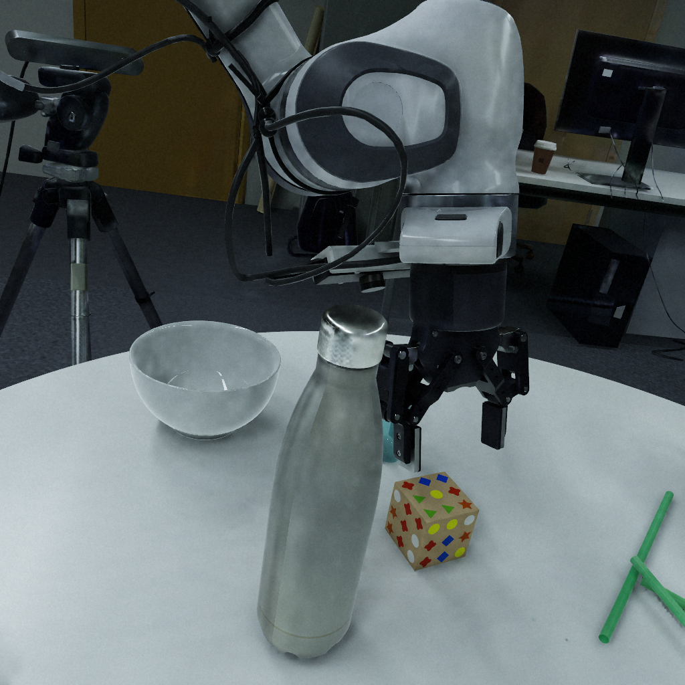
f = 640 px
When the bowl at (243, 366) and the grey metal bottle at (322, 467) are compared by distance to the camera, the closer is the grey metal bottle.
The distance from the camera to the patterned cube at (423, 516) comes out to 52 centimeters.
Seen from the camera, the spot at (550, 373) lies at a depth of 93 centimeters.
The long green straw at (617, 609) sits 52 centimeters from the camera.
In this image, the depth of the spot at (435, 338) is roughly 49 centimeters.
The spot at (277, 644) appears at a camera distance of 44 centimeters.
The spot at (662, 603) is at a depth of 55 centimeters.
